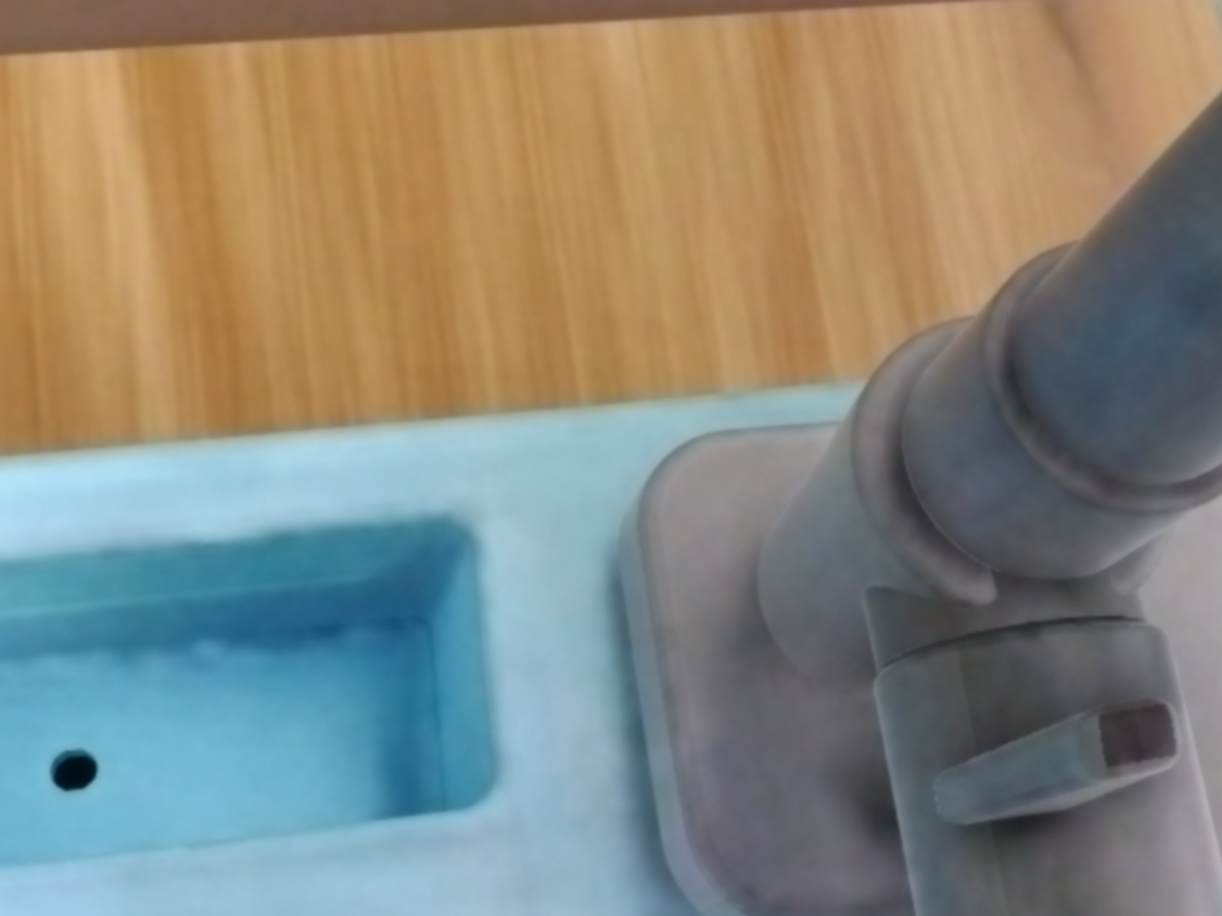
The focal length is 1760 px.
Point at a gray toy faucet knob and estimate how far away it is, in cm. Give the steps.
Position in the image: (1103, 845)
Edges: (910, 888), (1214, 831)
Apparent size = √((1214 - 910)² + (888 - 831)²) = 309 px
True size ≈ 2.4 cm
Depth = focal length × true size / apparent size = 1760 × 2.4 / 309 = 13.7 cm
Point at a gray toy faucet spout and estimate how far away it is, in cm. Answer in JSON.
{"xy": [1217, 276], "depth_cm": 10.3}
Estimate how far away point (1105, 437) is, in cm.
12.2
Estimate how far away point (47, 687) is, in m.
0.224
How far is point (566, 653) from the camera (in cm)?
19.1
